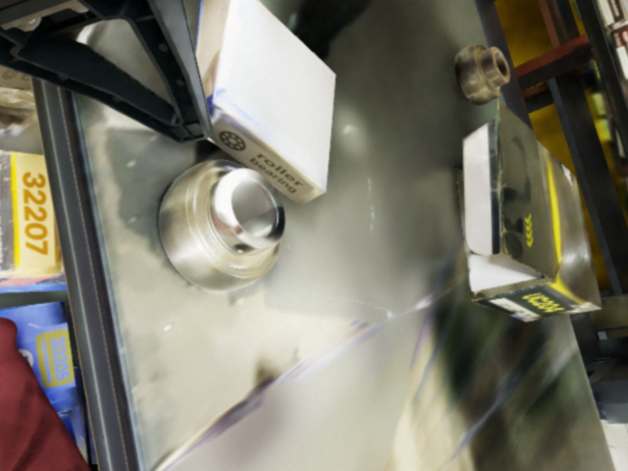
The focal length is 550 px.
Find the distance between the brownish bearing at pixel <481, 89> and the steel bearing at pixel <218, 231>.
11.9 inches.
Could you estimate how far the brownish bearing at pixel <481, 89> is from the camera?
16.5 inches.
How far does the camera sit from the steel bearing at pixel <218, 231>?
7.3 inches.
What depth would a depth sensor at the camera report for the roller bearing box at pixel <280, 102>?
9.3 inches.
